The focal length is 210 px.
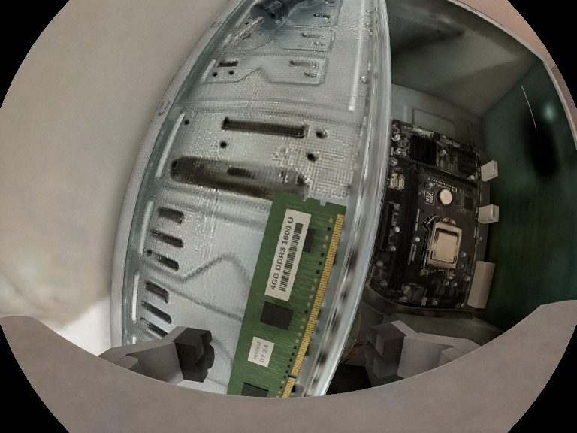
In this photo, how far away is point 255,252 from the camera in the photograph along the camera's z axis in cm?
8.9

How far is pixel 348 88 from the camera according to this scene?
91 mm

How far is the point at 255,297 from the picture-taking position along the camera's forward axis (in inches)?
3.29

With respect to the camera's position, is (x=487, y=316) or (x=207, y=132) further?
(x=487, y=316)

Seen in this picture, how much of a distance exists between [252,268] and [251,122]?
71 mm

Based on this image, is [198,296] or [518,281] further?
[518,281]

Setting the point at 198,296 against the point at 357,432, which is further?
the point at 198,296

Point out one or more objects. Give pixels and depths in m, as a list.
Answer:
- green ram module (287, 328): 0.079 m

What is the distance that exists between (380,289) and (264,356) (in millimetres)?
183

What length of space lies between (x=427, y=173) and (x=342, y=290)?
22.6 centimetres

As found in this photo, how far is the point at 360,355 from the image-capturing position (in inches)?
8.61

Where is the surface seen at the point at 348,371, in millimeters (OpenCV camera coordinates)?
(73, 188, 202)

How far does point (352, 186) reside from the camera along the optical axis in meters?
0.086

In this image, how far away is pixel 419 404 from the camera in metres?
0.020

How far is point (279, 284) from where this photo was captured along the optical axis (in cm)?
8.2

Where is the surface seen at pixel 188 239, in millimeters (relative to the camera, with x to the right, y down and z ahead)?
(-48, 11, 95)

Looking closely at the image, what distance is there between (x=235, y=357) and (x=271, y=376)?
0.75 inches

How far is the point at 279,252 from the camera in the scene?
0.083 m
